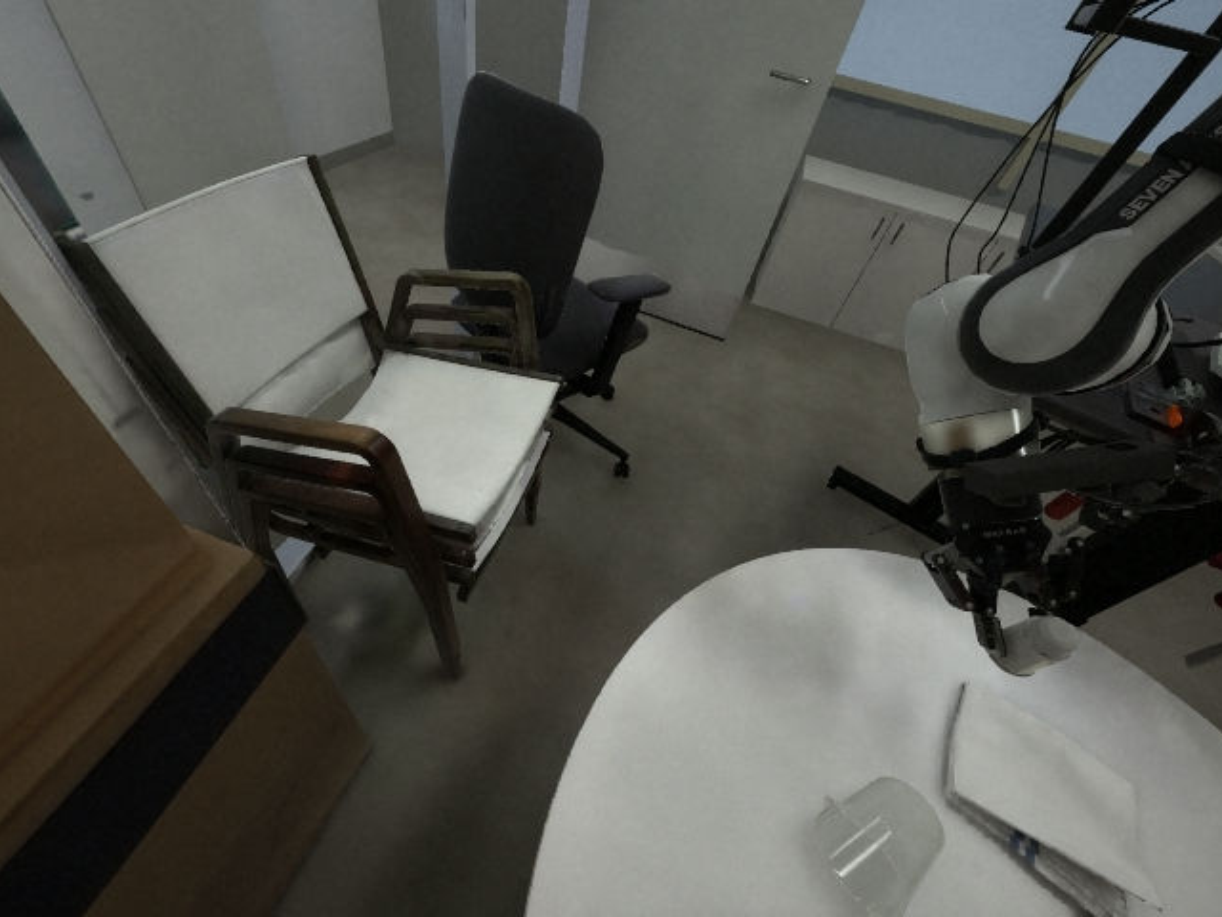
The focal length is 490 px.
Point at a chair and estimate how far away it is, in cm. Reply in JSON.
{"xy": [461, 438], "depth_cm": 101.1}
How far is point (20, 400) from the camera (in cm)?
34.3
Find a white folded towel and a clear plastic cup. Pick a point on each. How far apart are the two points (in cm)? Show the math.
White folded towel: pixel (1089, 837), depth ≈ 48.2 cm
Clear plastic cup: pixel (850, 831), depth ≈ 47.7 cm
Offset across the image ≈ 23.6 cm
Depth offset = 48.2 - 47.7 = 0.5 cm
Straight-line distance = sqrt(offset across the image^2 + depth offset^2) = sqrt(23.6^2 + 0.5^2) = 23.6 cm
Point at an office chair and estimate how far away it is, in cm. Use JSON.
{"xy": [518, 207], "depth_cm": 104.0}
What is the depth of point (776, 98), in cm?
176.5
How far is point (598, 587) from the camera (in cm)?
144.0
